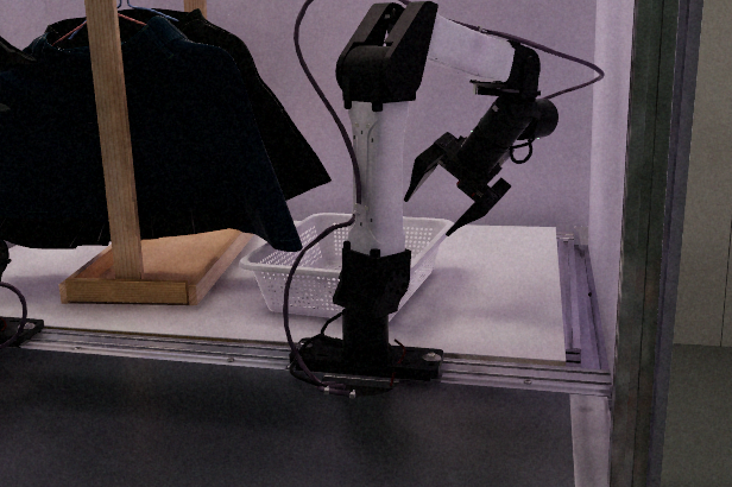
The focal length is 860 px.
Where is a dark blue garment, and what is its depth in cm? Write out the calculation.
Position in the image: (168, 112)
Opposite edges: (133, 167), (256, 123)
Size in the image = √((256 - 133)² + (167 - 123)²) = 131 px
Actual size ≈ 21.6 cm
Depth = focal length · actual size / size in the image = 860 · 21.6 / 131 = 141.8 cm
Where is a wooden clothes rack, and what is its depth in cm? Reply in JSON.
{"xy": [133, 276], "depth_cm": 142.5}
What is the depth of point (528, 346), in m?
1.18
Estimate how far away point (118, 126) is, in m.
1.36
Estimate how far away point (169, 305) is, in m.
1.42
